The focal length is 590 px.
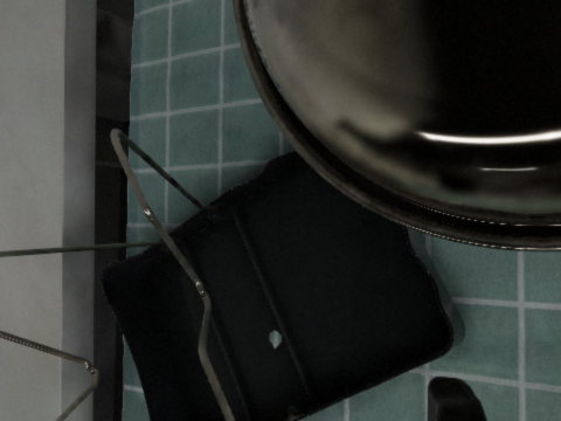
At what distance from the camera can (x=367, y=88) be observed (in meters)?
0.167

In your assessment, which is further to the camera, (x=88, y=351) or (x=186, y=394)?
(x=88, y=351)

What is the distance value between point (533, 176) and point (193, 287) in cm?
28.5

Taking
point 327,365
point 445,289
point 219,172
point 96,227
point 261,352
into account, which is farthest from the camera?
point 96,227

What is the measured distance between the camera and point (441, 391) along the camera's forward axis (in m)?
0.103

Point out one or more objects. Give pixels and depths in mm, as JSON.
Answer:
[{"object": "black rack", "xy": [278, 261], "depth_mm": 365}, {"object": "silver pot", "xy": [258, 74], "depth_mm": 226}]

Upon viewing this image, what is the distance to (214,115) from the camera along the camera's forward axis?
401mm

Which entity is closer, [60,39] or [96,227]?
[60,39]

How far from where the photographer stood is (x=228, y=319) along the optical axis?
38.3 centimetres

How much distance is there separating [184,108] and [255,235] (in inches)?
4.33

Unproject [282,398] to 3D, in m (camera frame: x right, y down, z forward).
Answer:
(0.001, 0.113, 0.358)

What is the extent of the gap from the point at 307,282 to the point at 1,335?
0.540 feet

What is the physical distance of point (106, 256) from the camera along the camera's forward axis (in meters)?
1.489

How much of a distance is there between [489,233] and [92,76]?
16.77 inches

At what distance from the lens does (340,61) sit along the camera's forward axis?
6.75 inches

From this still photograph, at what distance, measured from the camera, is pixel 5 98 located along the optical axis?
21.22 inches

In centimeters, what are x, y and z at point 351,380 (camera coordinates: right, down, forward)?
(4.0, 9.6, 33.4)

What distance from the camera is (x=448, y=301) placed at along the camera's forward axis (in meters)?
0.299
